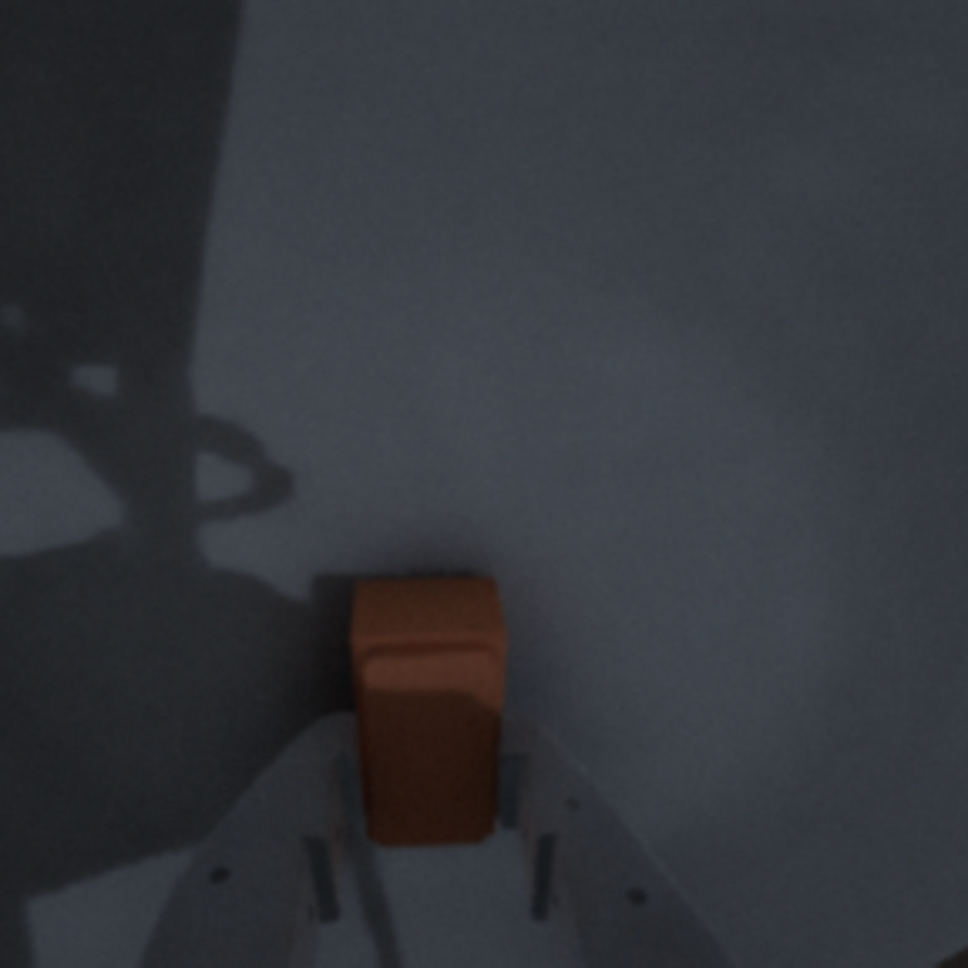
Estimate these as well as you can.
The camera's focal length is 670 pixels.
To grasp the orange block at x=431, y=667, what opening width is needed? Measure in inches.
0.6
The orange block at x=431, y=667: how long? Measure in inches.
1.3
